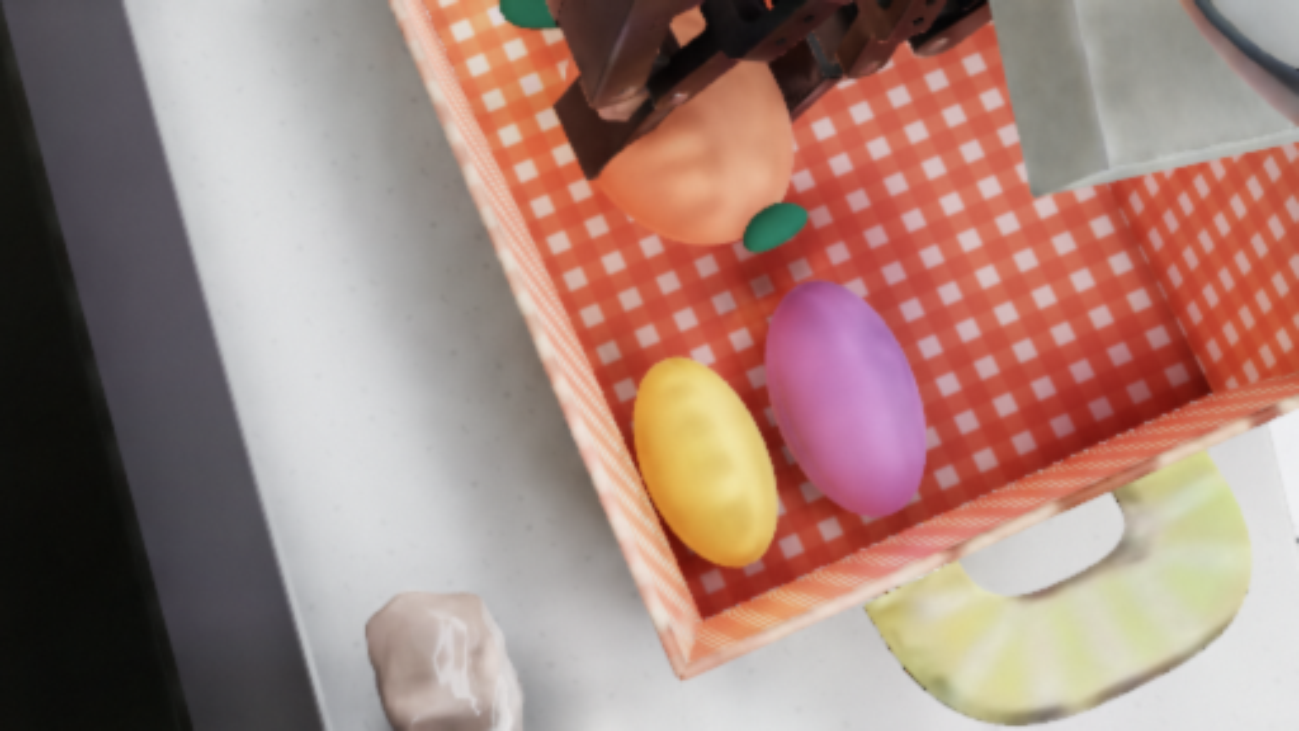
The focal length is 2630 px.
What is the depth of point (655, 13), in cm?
53.2
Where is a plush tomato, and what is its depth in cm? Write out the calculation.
Pixel: (721, 133)
Opposite edges: (651, 230), (791, 131)
Span in the image = √((791 − 651)² + (230 − 131)²) = 171 px
True span ≈ 4.1 cm
Depth = focal length × true span ÷ span in the image = 2630 × 4.1 ÷ 171 = 63.1 cm
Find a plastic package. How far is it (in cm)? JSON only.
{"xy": [422, 638], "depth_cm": 55.5}
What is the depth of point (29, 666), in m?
0.556
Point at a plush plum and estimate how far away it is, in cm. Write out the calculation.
Pixel: (828, 381)
Opposite edges: (791, 292), (900, 510)
Span in the image = √((900 − 791)² + (510 − 292)²) = 244 px
True span ≈ 5.9 cm
Depth = focal length × true span ÷ span in the image = 2630 × 5.9 ÷ 244 = 63.6 cm
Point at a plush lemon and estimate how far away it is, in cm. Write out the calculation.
Pixel: (706, 425)
Opposite edges: (655, 363), (753, 560)
Span in the image = √((753 − 655)² + (560 − 363)²) = 220 px
True span ≈ 5.3 cm
Depth = focal length × true span ÷ span in the image = 2630 × 5.3 ÷ 220 = 63.4 cm
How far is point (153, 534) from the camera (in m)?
0.644
